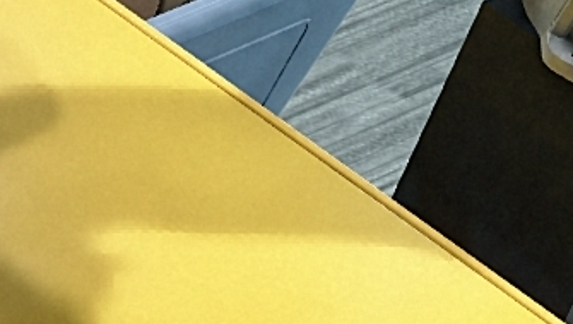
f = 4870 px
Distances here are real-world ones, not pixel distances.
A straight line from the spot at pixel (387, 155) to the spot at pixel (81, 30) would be 1.62 meters long.
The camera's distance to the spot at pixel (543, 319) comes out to 2.84 meters.
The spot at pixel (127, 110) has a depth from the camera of 2.86 meters.
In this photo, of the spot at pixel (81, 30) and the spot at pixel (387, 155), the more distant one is the spot at pixel (387, 155).
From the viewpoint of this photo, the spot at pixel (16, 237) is 2.70 meters away.
